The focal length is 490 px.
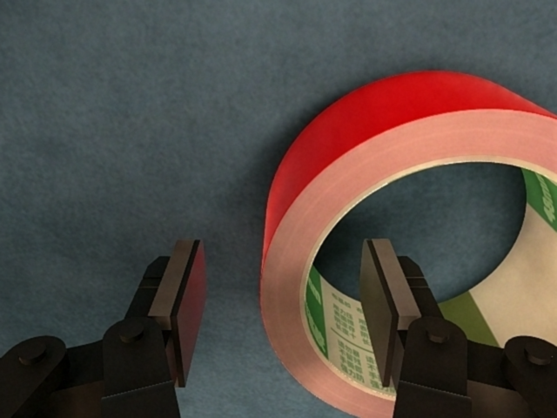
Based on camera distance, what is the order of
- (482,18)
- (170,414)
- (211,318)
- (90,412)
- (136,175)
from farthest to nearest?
(211,318) → (136,175) → (482,18) → (90,412) → (170,414)

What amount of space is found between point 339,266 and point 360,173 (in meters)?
0.073

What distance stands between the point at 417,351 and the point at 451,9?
3.98 inches

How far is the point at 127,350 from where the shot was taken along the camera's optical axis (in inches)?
3.90

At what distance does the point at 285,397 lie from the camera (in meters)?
0.217

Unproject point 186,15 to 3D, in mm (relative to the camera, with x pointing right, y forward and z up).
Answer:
(-27, 146, 57)

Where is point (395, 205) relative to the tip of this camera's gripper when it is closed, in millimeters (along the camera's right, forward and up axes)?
(40, 29, 20)

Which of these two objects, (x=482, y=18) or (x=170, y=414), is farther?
(x=482, y=18)

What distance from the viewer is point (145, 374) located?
0.306ft

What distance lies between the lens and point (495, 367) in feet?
0.334

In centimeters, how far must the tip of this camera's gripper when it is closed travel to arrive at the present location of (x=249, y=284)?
4.8

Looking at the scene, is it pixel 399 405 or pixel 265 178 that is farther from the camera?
pixel 265 178

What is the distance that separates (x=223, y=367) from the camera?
20.9 cm

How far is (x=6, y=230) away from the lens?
0.589 ft

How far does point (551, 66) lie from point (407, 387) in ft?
0.387

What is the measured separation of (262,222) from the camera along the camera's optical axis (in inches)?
6.98

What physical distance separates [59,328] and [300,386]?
10.4 cm

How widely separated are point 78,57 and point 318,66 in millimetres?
74

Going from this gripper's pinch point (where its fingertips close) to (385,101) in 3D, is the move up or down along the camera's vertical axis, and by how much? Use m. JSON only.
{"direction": "up", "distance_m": 0.048}

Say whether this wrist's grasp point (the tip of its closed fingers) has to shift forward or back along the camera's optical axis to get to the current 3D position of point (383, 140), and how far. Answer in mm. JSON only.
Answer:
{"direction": "back", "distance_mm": 29}

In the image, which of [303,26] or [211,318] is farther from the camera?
[211,318]

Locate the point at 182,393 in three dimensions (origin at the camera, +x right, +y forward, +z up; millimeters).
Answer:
(-42, 216, -81)

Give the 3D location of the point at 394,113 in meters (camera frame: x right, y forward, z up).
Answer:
(0.029, 0.122, 0.024)

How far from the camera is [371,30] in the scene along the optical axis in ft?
0.483

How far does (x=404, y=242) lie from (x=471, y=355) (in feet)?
0.257

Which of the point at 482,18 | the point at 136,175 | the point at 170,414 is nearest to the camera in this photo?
the point at 170,414

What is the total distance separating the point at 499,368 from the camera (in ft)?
0.333
